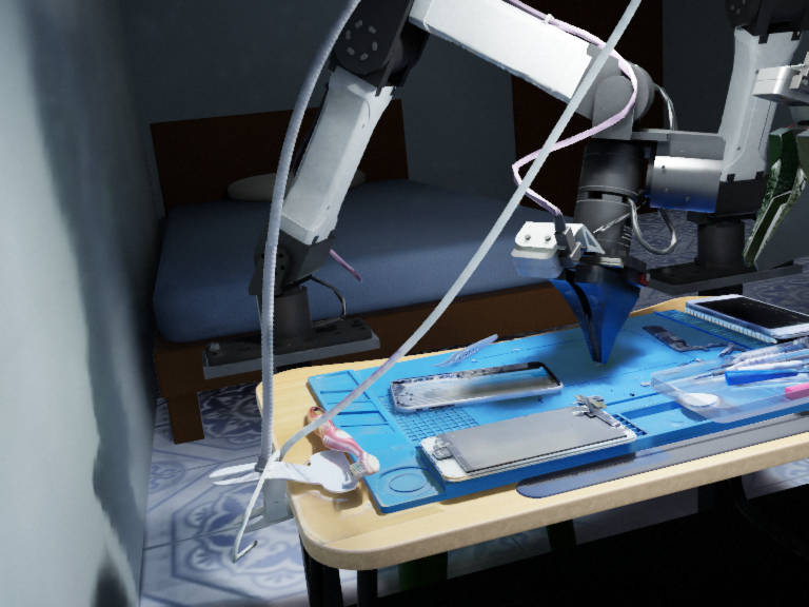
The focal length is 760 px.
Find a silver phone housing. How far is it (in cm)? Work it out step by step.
Location: (401, 390)
Endpoints: (392, 397), (555, 376)
Apparent size = sqrt((555 - 392)**2 + (397 - 376)**2) = 164 px
True size ~ 15.9 cm
Depth = focal length * true size / apparent size = 760 * 15.9 / 164 = 73.7 cm
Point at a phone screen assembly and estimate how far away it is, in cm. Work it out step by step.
Location: (448, 454)
Endpoints: (428, 458), (611, 417)
Apparent size = sqrt((611 - 428)**2 + (458 - 417)**2) = 188 px
True size ~ 15.2 cm
Depth = focal length * true size / apparent size = 760 * 15.2 / 188 = 61.4 cm
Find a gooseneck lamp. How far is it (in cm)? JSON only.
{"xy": [269, 254], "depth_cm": 53.1}
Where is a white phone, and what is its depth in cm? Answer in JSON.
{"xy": [796, 324], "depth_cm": 78.4}
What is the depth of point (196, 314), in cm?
173.7
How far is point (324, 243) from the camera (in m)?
0.89
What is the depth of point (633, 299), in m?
0.75
